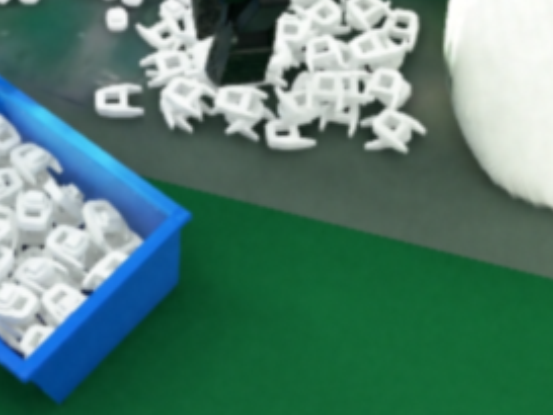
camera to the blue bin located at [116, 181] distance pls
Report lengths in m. 1.42 metres
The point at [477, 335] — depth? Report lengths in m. 1.43 metres
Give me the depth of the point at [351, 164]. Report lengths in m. 1.51 metres
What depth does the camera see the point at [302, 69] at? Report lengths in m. 1.56 metres
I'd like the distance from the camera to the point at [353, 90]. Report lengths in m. 1.52 metres
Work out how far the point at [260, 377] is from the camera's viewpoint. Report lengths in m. 1.41 metres
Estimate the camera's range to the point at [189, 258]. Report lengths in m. 1.47 metres
